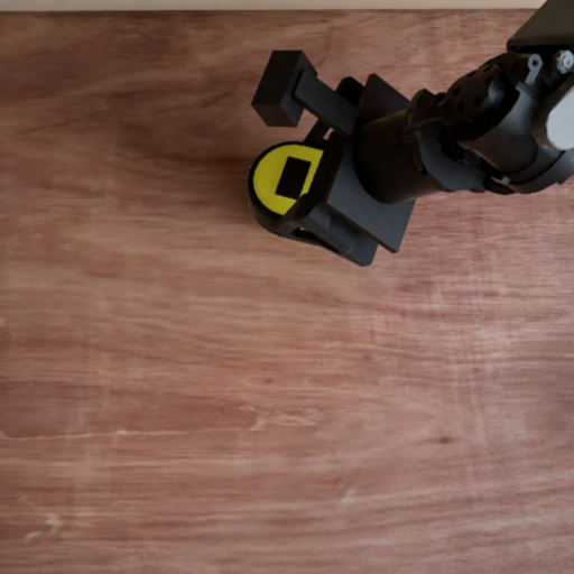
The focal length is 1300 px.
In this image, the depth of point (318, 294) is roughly 0.944m.
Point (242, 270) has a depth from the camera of 0.952m.
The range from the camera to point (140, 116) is 1.005m.
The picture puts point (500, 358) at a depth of 0.924m.
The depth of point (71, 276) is 0.951m.
